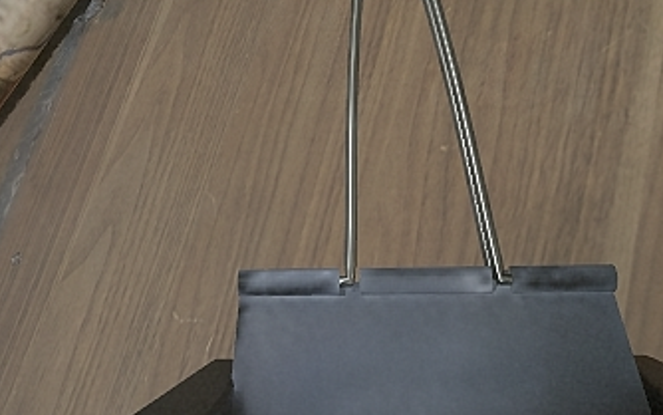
Straight-line distance, pixel (399, 225) to the binder clip seen at (320, 398)? Roughly is fine. Spell it out.
=> twenty-two centimetres
What depth would a depth sensor at the camera report for pixel (362, 126)? Roughly is fine. Spell it out.
=> thirty-four centimetres
How far does the binder clip seen at (320, 398) lie from the point of view of this shot? Roughly is fine. Spell it out.
=> ten centimetres
Determine whether pixel (274, 183) is positioned at a distance of less than 25 centimetres from the camera. True or false?
=> false
Depth estimate for pixel (86, 151), please. Roughly is fine. Spell it out.
=> forty-four centimetres
camera to pixel (598, 130) distance pls
Roughly is fine. Spell it out.
=> twenty-eight centimetres
I'd like the distance from the camera to pixel (562, 173). Roughly is fine. Spell it out.
=> twenty-eight centimetres
